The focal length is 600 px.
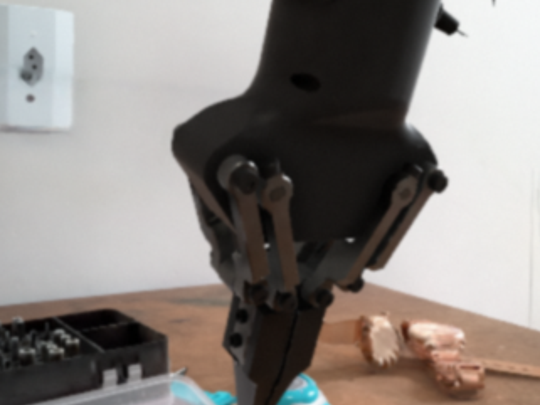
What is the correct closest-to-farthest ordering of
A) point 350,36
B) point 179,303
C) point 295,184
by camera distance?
point 350,36 < point 295,184 < point 179,303

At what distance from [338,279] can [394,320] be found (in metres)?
0.376

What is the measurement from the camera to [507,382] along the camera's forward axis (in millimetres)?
399

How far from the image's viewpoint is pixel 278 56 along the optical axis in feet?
0.563

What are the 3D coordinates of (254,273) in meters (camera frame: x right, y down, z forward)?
(-0.004, 0.021, 0.178)

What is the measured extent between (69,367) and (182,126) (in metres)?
0.174

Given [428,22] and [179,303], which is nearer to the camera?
[428,22]

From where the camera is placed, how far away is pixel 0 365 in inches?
11.49

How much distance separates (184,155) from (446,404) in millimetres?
267

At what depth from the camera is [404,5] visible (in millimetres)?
160

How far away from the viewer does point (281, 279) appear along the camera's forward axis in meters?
0.186

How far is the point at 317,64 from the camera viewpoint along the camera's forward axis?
0.164 metres

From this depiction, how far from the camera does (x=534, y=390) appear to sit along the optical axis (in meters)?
0.384

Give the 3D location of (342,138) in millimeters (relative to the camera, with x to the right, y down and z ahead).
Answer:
(22, -20, 184)

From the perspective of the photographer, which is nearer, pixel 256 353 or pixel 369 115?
pixel 369 115

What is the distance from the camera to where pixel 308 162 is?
0.181 metres

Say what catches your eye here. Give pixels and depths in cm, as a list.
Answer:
- rose gold link watch [414, 335]: 43.3 cm

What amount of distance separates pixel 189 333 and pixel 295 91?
38.3 cm
